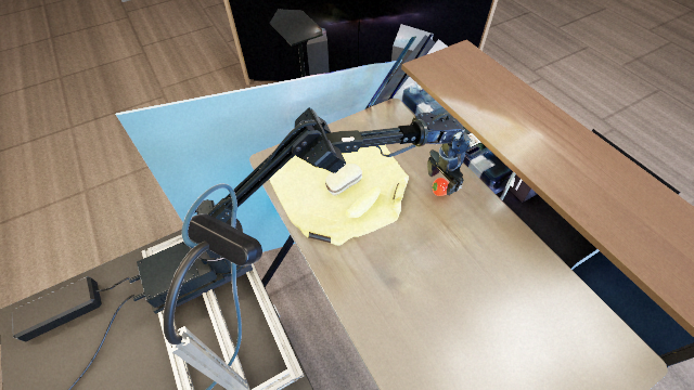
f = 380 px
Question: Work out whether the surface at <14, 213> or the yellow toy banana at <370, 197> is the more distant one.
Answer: surface at <14, 213>

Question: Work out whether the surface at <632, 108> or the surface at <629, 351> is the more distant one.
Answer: surface at <632, 108>

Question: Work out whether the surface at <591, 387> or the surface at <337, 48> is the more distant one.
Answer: surface at <337, 48>

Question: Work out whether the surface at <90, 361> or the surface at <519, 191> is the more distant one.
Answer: surface at <519, 191>

